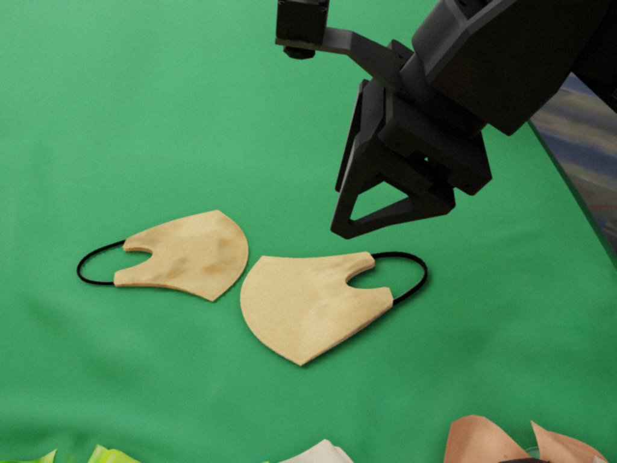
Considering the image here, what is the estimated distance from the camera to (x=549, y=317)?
404 mm

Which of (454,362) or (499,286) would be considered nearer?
(454,362)

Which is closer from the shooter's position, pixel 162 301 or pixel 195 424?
pixel 195 424

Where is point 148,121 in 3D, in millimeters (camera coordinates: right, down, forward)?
(-203, -140, 684)

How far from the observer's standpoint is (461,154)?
11.10 inches

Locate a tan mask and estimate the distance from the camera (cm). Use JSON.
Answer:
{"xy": [206, 270], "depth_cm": 46.5}

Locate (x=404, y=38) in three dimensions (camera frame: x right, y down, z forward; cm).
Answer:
(14.2, -28.7, 80.2)

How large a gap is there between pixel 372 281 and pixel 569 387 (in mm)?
162

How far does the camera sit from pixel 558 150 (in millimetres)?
1811

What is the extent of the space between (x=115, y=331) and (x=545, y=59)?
35.8 cm

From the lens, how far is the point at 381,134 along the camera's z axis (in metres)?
0.272

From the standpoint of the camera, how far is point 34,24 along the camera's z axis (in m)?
0.998

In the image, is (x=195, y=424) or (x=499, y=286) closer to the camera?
(x=195, y=424)

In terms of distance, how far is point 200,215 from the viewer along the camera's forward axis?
52.5 cm

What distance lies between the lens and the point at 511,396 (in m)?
0.359

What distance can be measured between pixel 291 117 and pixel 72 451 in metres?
0.437

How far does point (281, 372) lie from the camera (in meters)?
0.389

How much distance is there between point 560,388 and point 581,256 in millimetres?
134
